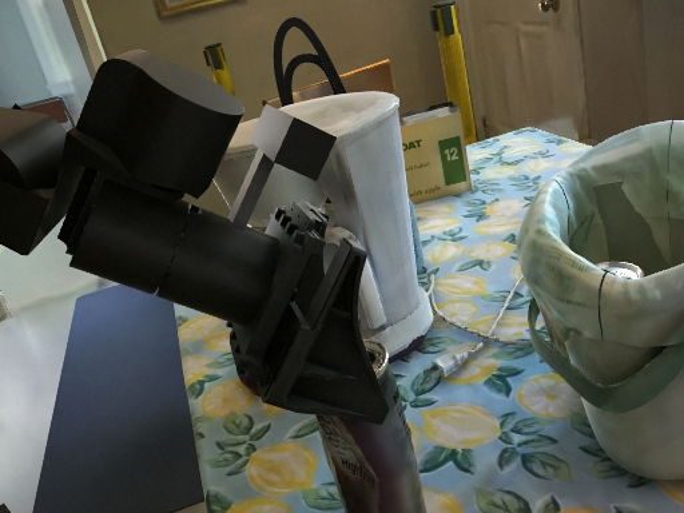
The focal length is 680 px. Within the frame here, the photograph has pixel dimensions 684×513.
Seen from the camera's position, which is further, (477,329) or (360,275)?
(477,329)

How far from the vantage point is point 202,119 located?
332 mm

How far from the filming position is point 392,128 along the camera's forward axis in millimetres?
753

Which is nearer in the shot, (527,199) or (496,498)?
(496,498)

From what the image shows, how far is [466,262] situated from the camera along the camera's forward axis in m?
1.05

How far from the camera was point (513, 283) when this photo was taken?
95.1 centimetres

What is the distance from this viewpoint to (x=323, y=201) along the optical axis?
0.79 meters

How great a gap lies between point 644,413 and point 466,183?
82.4 cm

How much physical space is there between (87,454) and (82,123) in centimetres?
201.7

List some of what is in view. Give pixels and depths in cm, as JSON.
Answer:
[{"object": "pale green container", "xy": [660, 166], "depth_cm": 68.0}, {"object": "unplugged power cord", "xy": [448, 360], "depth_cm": 78.6}]

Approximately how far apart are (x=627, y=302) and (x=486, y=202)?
2.610 ft

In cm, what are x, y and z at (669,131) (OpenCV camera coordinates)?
(32.0, -12.2, 66.7)

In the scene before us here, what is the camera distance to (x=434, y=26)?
219.8 centimetres

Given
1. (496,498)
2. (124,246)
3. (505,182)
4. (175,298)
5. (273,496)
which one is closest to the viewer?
(124,246)

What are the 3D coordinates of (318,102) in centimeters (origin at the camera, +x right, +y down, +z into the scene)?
(-2.8, -18.6, 82.4)

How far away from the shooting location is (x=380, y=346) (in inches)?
17.69

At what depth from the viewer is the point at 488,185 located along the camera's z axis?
1334 mm

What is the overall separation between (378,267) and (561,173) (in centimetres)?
22.4
